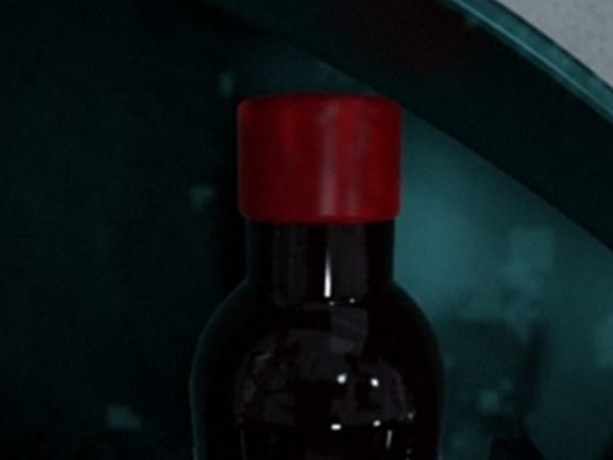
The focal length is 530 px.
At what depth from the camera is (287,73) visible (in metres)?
0.10

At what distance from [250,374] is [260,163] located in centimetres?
2.9

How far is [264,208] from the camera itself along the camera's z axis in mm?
74

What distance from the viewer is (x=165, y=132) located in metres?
0.10

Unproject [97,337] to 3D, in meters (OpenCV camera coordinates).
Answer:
(-0.045, 0.023, 0.108)

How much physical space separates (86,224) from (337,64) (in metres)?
0.06

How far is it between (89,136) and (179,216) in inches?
1.00

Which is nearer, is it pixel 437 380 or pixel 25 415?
pixel 437 380

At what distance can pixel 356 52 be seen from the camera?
8.2 centimetres

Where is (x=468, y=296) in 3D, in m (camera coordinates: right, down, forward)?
(0.034, 0.014, 0.109)

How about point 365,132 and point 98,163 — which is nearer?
point 365,132

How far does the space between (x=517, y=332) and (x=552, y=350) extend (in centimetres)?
1.1

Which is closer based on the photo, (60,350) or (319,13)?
(319,13)

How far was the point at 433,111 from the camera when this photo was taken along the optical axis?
0.302 ft

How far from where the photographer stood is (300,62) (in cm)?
10.2

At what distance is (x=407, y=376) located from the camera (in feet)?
0.23

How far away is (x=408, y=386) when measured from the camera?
7.0 cm
